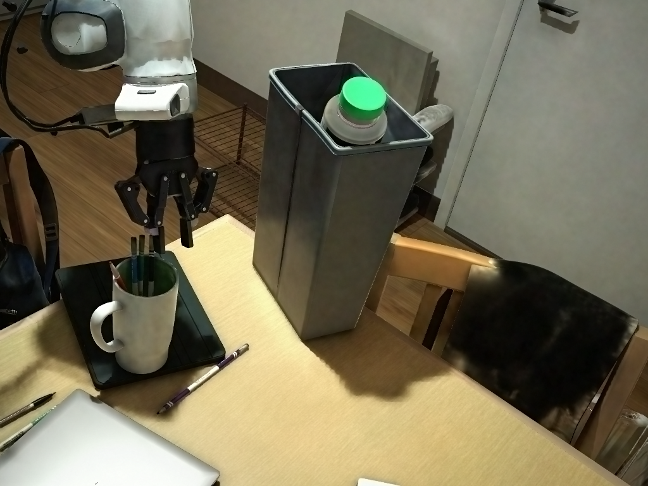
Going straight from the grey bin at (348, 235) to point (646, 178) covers 1.55 metres.
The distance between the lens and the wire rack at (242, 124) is 2.89 metres.
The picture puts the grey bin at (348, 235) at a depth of 1.11 metres.
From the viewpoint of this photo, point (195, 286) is 1.28 metres away.
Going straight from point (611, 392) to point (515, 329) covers 0.18 metres.
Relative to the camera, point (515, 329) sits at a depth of 1.30 metres.
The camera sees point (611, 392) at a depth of 1.27 metres.
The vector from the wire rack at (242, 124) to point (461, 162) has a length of 0.80 metres.
